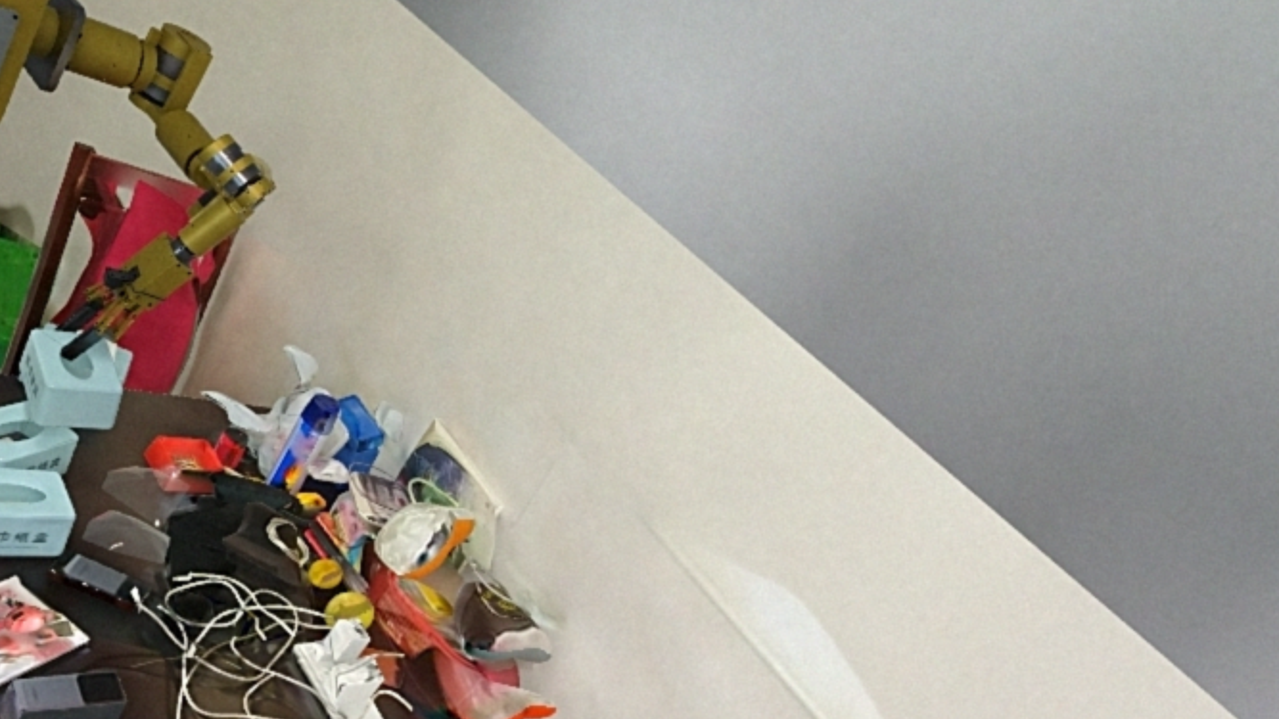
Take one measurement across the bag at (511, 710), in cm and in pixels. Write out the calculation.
Physical span ~ 12.5 cm
Endpoints: (464, 699), (540, 718)
Apparent span = sqrt((540 - 464)**2 + (718 - 699)**2) = 78 px
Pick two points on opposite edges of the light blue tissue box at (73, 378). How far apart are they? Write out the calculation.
Physical span ~ 15.1 cm
Endpoints: (21, 376), (120, 381)
Apparent span = sqrt((120 - 21)**2 + (381 - 376)**2) = 99 px
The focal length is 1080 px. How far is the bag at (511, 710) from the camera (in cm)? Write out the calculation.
Distance from the camera = focal length * physical span / apparent span = 1080 * 12.5 / 78 = 173.1 cm
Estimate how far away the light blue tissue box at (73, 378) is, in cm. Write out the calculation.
Distance from the camera = focal length * physical span / apparent span = 1080 * 15.1 / 99 = 164.7 cm
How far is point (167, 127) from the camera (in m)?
1.981
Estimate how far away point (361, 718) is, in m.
1.543
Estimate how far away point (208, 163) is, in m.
1.642
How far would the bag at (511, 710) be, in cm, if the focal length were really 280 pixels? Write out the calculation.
Distance from the camera = focal length * physical span / apparent span = 280 * 12.5 / 78 = 44.9 cm
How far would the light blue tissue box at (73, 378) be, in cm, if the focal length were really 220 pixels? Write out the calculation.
Distance from the camera = focal length * physical span / apparent span = 220 * 15.1 / 99 = 33.6 cm
